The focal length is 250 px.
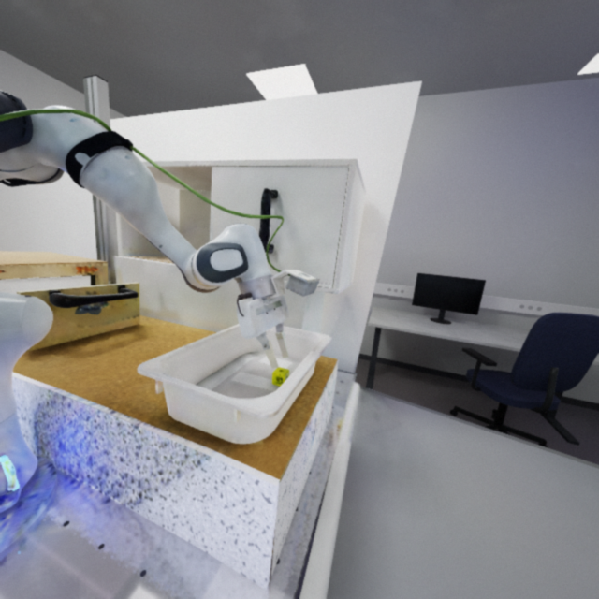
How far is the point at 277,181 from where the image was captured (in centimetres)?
80.0

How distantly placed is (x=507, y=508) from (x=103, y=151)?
1.107m

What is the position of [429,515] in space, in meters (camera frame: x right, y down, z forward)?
(0.281, 0.468, 0.534)

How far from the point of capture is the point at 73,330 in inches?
29.93

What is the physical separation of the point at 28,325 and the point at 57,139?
12.53 inches

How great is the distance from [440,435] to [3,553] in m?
1.011

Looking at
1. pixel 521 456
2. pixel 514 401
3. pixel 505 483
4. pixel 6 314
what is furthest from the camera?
pixel 514 401

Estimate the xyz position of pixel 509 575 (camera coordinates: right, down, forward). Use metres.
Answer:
(0.378, 0.495, 0.442)

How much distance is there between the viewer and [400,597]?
401mm

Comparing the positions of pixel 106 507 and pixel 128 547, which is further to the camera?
pixel 106 507

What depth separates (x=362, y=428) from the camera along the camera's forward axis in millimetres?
784

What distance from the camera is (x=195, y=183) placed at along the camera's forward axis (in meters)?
1.173

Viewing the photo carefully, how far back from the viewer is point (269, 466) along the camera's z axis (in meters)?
0.398

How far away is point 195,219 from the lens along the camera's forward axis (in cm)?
134.8

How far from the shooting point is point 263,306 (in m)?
0.587

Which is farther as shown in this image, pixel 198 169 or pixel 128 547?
pixel 198 169

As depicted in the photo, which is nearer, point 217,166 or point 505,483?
point 505,483

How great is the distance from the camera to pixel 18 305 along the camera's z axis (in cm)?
42.7

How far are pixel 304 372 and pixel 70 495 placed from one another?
1.794ft

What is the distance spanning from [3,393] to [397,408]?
3.403 ft

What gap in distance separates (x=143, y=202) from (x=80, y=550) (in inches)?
24.74

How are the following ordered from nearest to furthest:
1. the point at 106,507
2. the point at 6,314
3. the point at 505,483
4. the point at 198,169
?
the point at 6,314
the point at 106,507
the point at 505,483
the point at 198,169

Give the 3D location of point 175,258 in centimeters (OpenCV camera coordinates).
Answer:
(-29.8, -9.8, 59.2)
